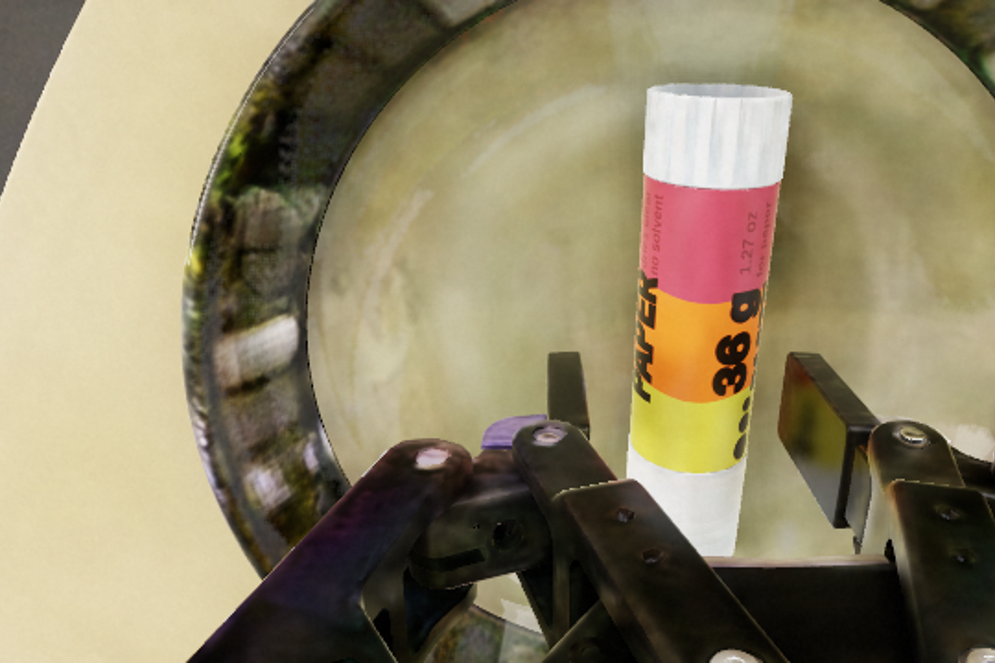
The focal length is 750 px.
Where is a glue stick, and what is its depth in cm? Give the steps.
Location: (697, 291)
Opposite edges: (696, 473), (720, 84)
Span in pixels = √((720 - 696)² + (473 - 84)²) = 390 px
Physical span ≈ 8.7 cm
Distance = focal length × physical span / span in pixels = 750 × 8.7 / 390 = 16.7 cm
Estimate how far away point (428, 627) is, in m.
0.11
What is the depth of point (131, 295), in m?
0.20
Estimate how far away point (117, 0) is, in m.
0.17
